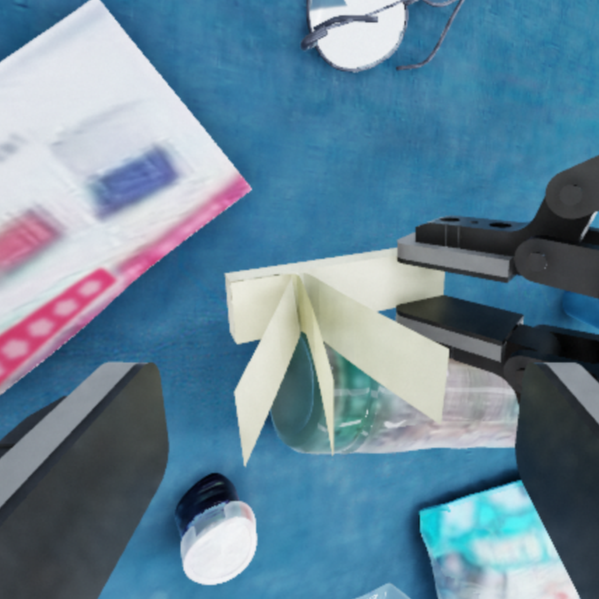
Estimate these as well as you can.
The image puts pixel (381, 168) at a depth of 23 cm.
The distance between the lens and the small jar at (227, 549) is 24 cm.
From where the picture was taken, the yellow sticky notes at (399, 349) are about 10 cm away.
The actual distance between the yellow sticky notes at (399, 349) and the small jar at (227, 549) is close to 19 cm.
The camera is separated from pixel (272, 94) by 20 cm.
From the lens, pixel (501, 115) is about 24 cm away.
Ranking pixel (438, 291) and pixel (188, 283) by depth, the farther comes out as pixel (188, 283).
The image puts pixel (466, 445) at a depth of 25 cm.
